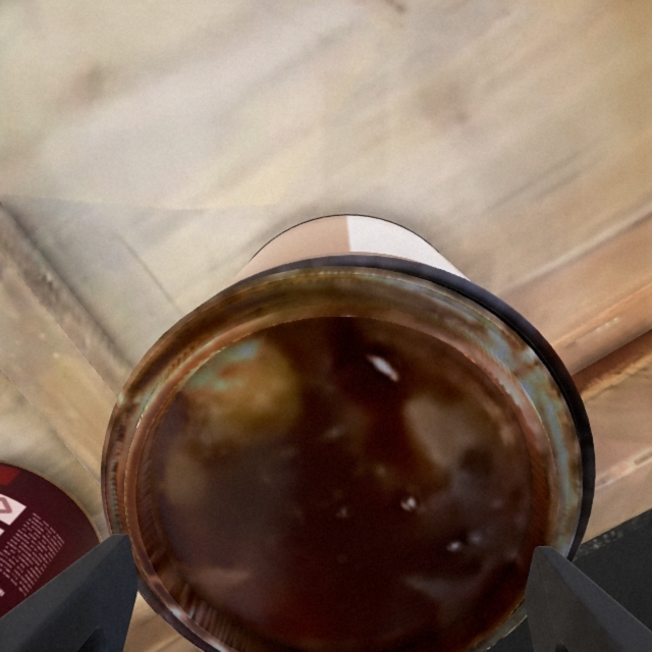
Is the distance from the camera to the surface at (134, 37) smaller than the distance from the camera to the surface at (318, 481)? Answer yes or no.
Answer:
No.
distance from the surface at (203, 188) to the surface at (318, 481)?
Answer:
Approximately 14.7 cm.
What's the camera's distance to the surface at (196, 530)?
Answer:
Approximately 13.2 cm.
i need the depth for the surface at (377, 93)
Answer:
Approximately 22.1 cm.
